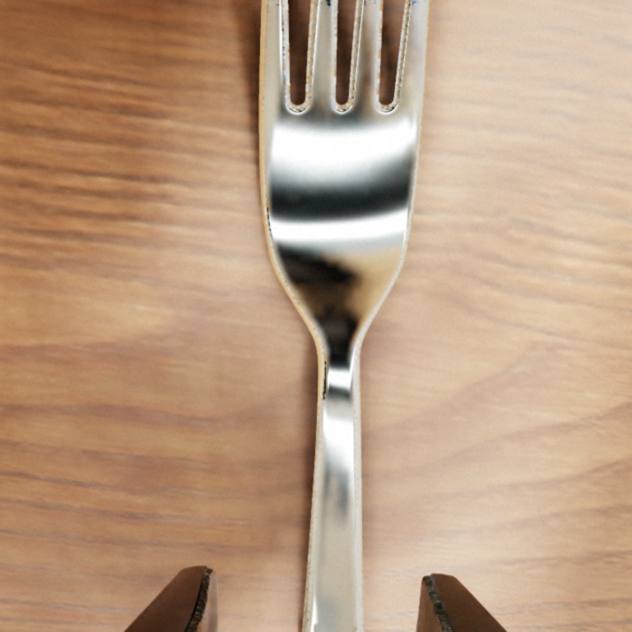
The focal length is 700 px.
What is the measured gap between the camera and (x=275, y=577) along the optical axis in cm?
14.4

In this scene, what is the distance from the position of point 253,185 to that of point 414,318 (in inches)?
1.45

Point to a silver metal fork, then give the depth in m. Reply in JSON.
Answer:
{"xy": [327, 216], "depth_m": 0.117}

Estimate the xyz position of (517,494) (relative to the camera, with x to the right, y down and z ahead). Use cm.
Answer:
(4.0, 3.6, 14.0)

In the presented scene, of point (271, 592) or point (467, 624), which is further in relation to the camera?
point (271, 592)

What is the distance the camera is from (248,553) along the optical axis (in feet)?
0.465

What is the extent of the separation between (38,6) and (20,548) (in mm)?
99

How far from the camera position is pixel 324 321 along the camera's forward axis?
120 mm

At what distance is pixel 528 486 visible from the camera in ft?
0.458

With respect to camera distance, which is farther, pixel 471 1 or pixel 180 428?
pixel 180 428

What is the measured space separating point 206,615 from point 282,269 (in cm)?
5.7

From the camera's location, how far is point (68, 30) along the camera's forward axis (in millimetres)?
107

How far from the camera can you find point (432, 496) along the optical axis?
13.9 cm

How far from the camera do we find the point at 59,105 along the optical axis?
0.111 metres

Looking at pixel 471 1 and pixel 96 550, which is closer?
pixel 471 1

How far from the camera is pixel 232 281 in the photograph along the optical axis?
122 millimetres

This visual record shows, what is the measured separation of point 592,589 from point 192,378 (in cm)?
9.6

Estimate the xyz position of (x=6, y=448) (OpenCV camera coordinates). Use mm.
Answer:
(-58, 25, 131)
